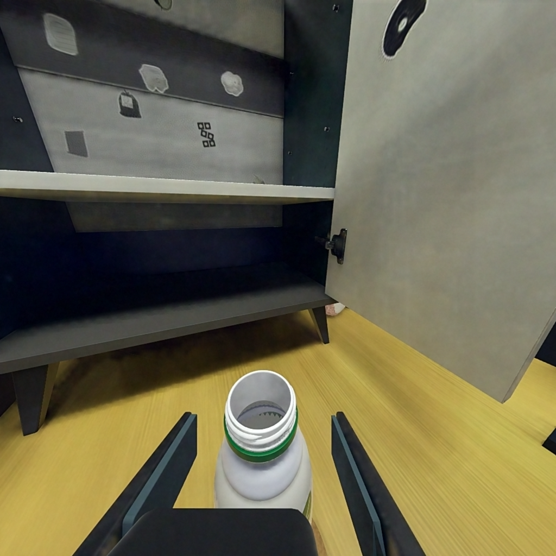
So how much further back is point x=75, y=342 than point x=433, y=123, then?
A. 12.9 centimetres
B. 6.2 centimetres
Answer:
B
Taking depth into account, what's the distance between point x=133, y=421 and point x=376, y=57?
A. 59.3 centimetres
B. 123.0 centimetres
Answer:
A
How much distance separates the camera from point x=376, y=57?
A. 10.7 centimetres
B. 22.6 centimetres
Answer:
B
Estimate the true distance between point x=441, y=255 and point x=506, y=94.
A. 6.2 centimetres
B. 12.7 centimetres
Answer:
B
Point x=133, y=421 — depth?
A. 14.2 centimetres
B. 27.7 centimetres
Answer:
B
